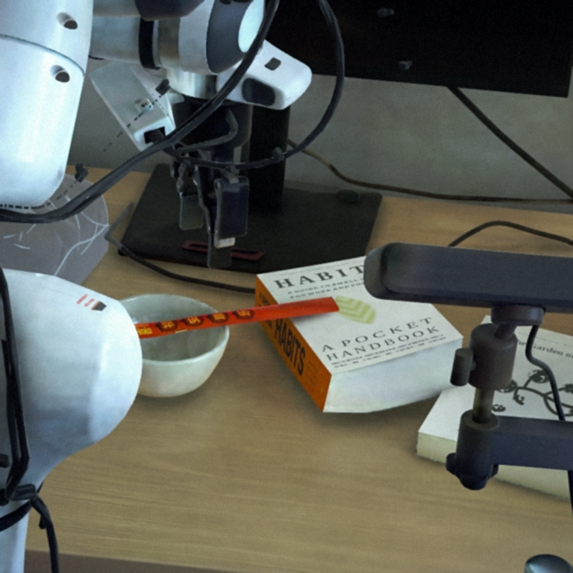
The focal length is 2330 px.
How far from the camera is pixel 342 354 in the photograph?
223.0 cm

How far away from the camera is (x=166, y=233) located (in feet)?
8.250

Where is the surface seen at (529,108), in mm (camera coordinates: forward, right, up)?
(2636, 275, 202)

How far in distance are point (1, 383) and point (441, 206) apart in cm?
127.5

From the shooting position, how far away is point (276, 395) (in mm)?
2276

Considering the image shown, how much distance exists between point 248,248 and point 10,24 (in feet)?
3.425

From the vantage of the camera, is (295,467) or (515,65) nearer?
(295,467)

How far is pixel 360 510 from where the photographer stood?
6.951ft

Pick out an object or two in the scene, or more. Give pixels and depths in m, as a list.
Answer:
- black cable (163, 272): 2.457 m

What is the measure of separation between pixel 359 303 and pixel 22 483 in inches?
34.44

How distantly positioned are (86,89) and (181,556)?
791 millimetres

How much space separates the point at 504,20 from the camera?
2360 millimetres

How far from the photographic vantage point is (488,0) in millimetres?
2351

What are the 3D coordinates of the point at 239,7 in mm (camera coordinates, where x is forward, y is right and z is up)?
(1980, -40, 238)

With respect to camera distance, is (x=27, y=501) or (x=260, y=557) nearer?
(x=27, y=501)

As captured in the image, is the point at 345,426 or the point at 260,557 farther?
the point at 345,426

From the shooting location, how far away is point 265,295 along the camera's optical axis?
92.68 inches

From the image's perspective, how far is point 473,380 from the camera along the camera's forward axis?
132.3 centimetres
